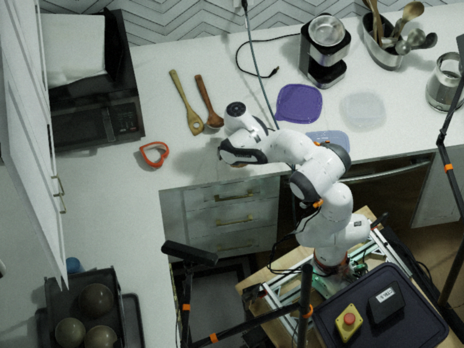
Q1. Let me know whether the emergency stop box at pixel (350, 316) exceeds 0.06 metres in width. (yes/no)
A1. yes

